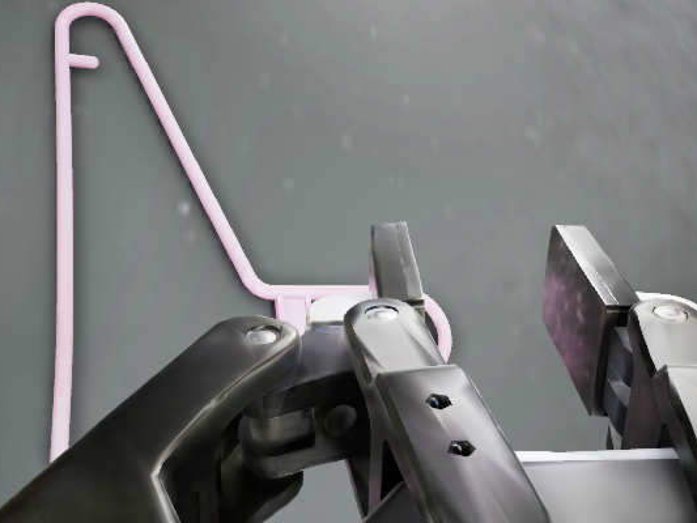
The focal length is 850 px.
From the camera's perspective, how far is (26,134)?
1.390 feet

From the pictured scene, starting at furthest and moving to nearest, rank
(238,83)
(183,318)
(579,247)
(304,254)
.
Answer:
(238,83)
(304,254)
(183,318)
(579,247)

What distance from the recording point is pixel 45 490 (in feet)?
0.301

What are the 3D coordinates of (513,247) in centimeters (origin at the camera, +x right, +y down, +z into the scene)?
(9.7, -0.8, 49.7)

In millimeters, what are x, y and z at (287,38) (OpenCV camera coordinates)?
(-37, -133, 507)

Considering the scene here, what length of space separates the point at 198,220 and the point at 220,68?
0.099m

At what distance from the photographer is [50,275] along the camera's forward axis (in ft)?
1.304

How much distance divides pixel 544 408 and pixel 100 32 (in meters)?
0.317

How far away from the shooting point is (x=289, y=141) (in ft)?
1.560

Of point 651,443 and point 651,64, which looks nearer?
point 651,443

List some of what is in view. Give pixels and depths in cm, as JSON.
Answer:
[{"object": "pink clothes hanger", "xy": [287, 300], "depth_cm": 42.8}]

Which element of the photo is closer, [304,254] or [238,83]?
[304,254]

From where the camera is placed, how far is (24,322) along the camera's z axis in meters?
0.384

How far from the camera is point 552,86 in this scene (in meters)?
0.568

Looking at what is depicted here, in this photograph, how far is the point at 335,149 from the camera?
1.588 ft

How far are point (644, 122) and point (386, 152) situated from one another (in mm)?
206

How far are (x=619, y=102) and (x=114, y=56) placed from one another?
338mm

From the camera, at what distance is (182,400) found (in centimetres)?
10.7
